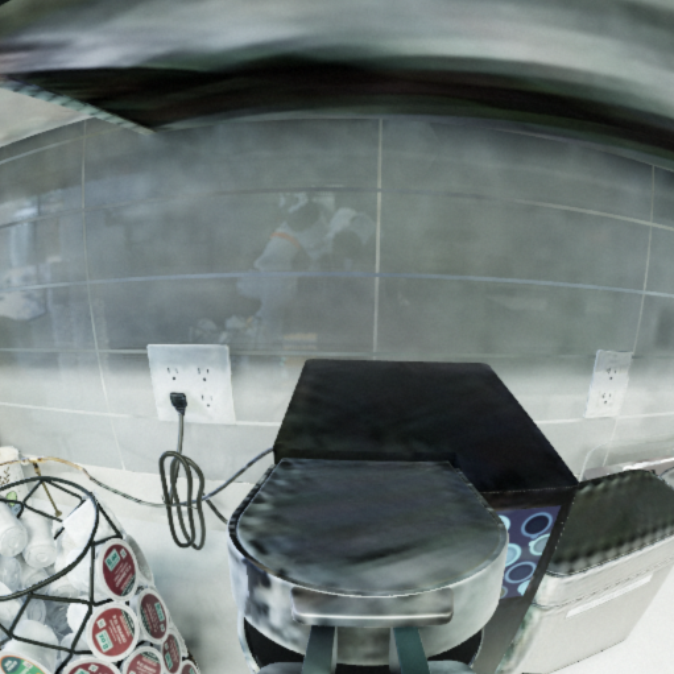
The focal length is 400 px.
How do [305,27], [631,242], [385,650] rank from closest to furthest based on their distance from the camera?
[385,650], [305,27], [631,242]

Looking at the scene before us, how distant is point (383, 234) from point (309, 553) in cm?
39.8

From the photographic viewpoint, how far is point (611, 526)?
11.86 inches

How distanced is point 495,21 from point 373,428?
287mm

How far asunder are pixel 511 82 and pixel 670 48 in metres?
0.15

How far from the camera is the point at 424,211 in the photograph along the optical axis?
0.46 meters

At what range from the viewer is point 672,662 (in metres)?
0.26

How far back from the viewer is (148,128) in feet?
1.35

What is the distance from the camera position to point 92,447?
0.57 metres

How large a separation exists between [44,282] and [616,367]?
0.86 metres

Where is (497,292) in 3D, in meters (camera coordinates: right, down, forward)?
(0.204, -0.058, 0.483)

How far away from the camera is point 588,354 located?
1.641ft

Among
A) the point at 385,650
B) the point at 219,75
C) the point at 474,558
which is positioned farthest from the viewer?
the point at 219,75

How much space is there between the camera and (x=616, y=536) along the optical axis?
288 millimetres

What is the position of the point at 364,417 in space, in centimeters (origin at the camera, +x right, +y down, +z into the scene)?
(2.1, 6.3, 30.9)

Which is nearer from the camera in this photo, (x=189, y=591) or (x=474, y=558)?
(x=474, y=558)

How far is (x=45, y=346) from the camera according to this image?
0.52 m

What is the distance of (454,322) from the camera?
49.5cm

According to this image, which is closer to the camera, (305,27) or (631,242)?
(305,27)

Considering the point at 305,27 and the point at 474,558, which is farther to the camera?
the point at 305,27

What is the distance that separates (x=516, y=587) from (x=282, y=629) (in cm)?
21.5

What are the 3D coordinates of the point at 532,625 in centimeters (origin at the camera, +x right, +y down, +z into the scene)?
(18.1, 27.0, 27.8)

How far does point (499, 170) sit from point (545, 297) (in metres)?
0.17
